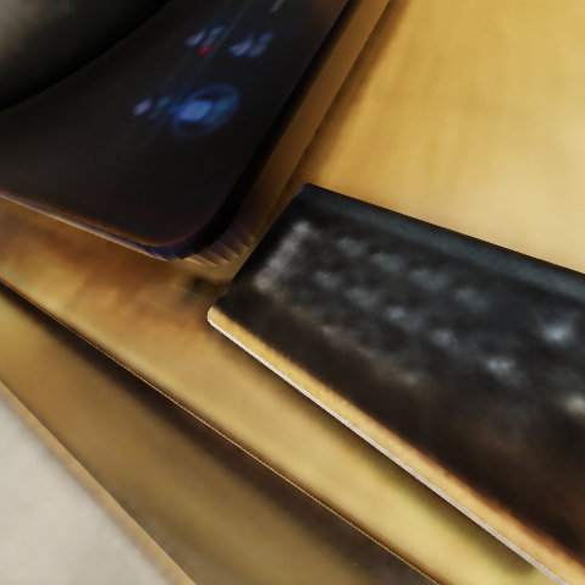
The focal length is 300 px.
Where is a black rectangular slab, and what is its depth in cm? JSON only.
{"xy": [525, 396], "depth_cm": 6.0}
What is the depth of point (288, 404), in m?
0.091
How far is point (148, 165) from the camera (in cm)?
9.1
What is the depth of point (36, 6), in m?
0.104
